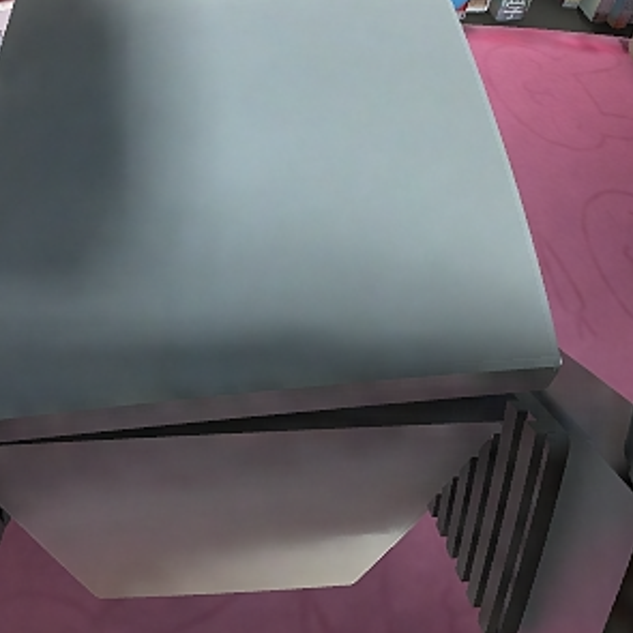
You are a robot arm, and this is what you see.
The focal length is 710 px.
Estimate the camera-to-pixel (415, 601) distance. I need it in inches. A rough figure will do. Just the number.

7

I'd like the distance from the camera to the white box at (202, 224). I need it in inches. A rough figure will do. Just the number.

2

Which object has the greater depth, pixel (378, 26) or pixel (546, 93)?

pixel (546, 93)

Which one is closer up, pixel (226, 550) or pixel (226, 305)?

pixel (226, 305)

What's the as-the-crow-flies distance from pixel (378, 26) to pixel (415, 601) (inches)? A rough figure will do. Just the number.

6

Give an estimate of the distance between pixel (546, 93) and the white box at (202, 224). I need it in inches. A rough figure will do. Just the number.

12

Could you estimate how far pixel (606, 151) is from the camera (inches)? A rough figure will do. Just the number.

12

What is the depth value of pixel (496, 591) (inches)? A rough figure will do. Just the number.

2

